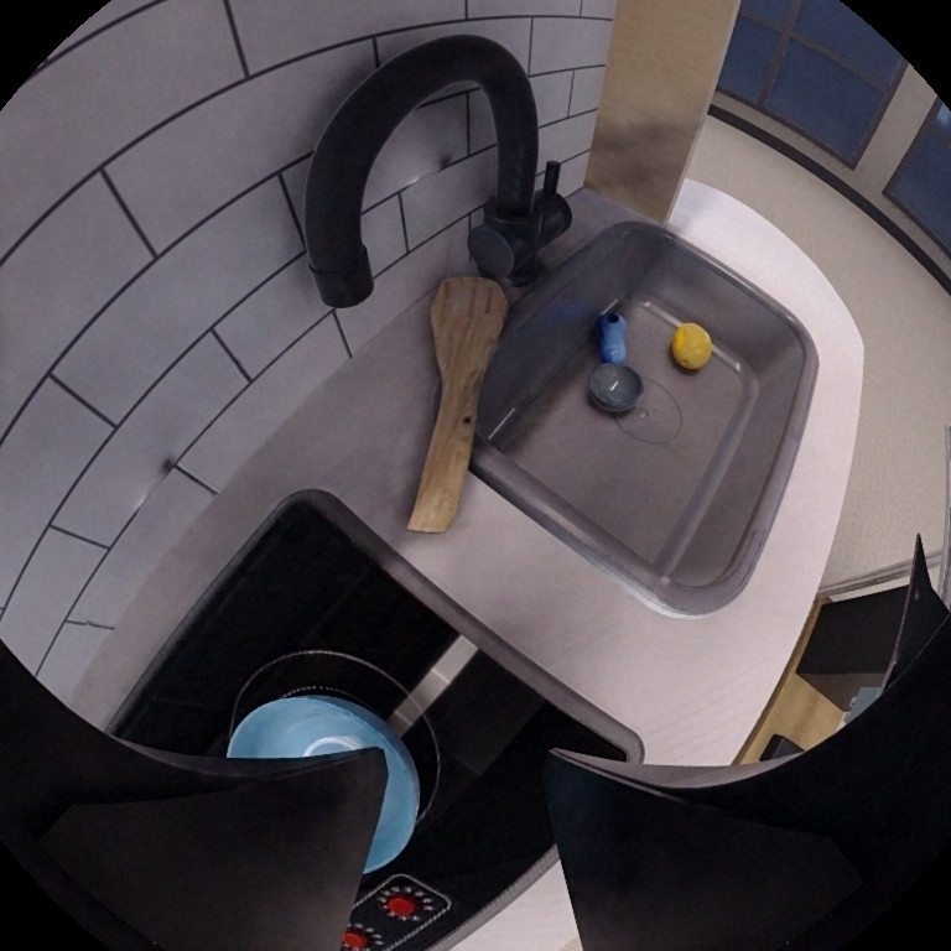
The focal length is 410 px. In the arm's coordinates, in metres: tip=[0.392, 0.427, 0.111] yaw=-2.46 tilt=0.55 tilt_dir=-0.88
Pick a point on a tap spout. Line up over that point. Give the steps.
Tap spout: pixel (333, 279)
Where the gripper would land: (469, 720)
Gap right in the picture: about -0.047 m
Gap up in the picture: about 0.145 m
Picture right, in the arm's axes = (cos(yaw), sin(yaw)) = (cos(-2.46), sin(-2.46)) = (-0.777, -0.630)
Picture up, in the arm's axes = (-sin(yaw), cos(yaw)) = (0.630, -0.777)
Move = gap right * picture right + gap up * picture up = -0.047 * (-0.777, -0.630) + 0.145 * (0.630, -0.777) = (0.128, -0.083) m
New position = tip + move = (0.392, 0.427) + (0.128, -0.083) = (0.520, 0.344) m
Length of the move = sqrt(0.128^2 + (-0.083)^2) = 0.153 m
Lined up before moving (within 0.02 m)? 0.153 >= 0.02, so no
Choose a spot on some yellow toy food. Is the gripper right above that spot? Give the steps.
Yellow toy food: pixel (700, 348)
Where the gripper would land: (469, 720)
Gap right in the picture: about 0.155 m
Gap up in the picture: about 0.207 m
Picture right, in the arm's axes = (cos(yaw), sin(yaw)) = (cos(-2.46), sin(-2.46)) = (-0.777, -0.630)
Picture up, in the arm's axes = (-sin(yaw), cos(yaw)) = (0.630, -0.777)
Move = gap right * picture right + gap up * picture up = 0.155 * (-0.777, -0.630) + 0.207 * (0.630, -0.777) = (0.010, -0.258) m
New position = tip + move = (0.392, 0.427) + (0.010, -0.258) = (0.402, 0.169) m
Length of the move = sqrt(0.010^2 + (-0.258)^2) = 0.258 m
Lined up (within 0.02 m)? 0.258 >= 0.02, so no
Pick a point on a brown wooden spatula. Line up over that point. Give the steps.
Brown wooden spatula: pixel (477, 317)
Where the gripper would land: (469, 720)
Gap right in the picture: about 0.003 m
Gap up in the picture: about 0.186 m
Picture right, in the arm's axes = (cos(yaw), sin(yaw)) = (cos(-2.46), sin(-2.46)) = (-0.777, -0.630)
Picture up, in the arm's axes = (-sin(yaw), cos(yaw)) = (0.630, -0.777)
Move = gap right * picture right + gap up * picture up = 0.003 * (-0.777, -0.630) + 0.186 * (0.630, -0.777) = (0.115, -0.146) m
New position = tip + move = (0.392, 0.427) + (0.115, -0.146) = (0.507, 0.281) m
Length of the move = sqrt(0.115^2 + (-0.146)^2) = 0.186 m
Lined up before moving (within 0.02 m)? 0.186 >= 0.02, so no
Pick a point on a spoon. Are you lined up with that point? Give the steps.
Spoon: pixel (607, 379)
Where the gripper would land: (469, 720)
Gap right in the picture: about 0.088 m
Gap up in the picture: about 0.191 m
Picture right, in the arm's axes = (cos(yaw), sin(yaw)) = (cos(-2.46), sin(-2.46)) = (-0.777, -0.630)
Picture up, in the arm's axes = (-sin(yaw), cos(yaw)) = (0.630, -0.777)
Move = gap right * picture right + gap up * picture up = 0.088 * (-0.777, -0.630) + 0.191 * (0.630, -0.777) = (0.052, -0.204) m
New position = tip + move = (0.392, 0.427) + (0.052, -0.204) = (0.444, 0.223) m
Length of the move = sqrt(0.052^2 + (-0.204)^2) = 0.211 m
Lined up (within 0.02 m)? 0.211 >= 0.02, so no
